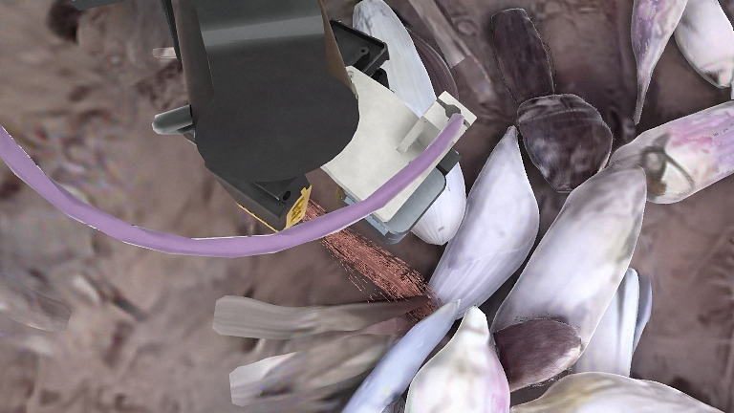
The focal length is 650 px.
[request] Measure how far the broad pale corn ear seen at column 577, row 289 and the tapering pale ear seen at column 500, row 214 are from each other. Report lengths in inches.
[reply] The distance is about 3.1 inches.
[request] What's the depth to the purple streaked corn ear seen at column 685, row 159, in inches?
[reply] Depth: 17.6 inches.
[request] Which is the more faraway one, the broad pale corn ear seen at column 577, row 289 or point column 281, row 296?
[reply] I think point column 281, row 296.
